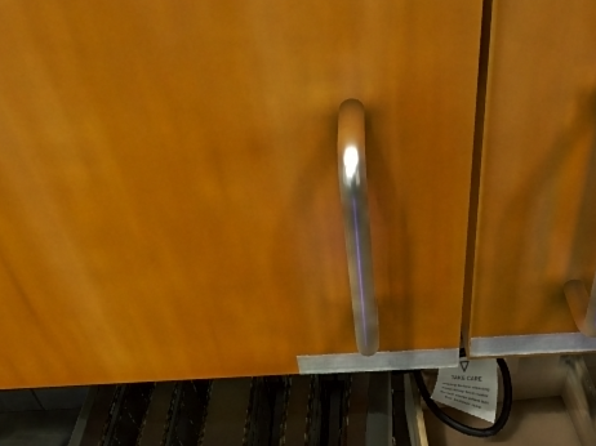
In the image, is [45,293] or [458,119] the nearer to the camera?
[458,119]

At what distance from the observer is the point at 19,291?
280mm

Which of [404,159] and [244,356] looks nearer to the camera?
[404,159]

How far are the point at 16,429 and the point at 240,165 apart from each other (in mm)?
784

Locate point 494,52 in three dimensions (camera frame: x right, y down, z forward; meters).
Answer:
(0.064, -0.056, 0.201)

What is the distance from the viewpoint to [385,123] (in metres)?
0.216

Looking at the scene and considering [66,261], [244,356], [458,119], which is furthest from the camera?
[244,356]

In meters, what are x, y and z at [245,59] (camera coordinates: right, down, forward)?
(-0.017, -0.052, 0.203)

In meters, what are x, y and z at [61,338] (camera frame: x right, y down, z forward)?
(-0.106, 0.052, 0.299)

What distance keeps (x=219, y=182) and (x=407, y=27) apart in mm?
88

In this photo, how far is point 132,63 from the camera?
0.676 feet

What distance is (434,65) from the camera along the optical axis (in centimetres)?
20.0

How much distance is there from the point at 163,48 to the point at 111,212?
0.074 m

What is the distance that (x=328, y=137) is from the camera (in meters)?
0.221

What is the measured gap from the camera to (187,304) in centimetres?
28.1

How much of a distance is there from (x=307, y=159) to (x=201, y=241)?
5.9 cm

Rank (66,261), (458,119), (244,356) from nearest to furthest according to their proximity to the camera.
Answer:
(458,119) < (66,261) < (244,356)

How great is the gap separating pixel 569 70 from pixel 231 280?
0.506 ft

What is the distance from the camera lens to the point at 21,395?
86.7 centimetres

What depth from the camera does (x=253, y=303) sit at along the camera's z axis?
0.914ft

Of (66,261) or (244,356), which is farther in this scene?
(244,356)

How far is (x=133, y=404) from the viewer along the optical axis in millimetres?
683

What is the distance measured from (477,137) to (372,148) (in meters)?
0.042
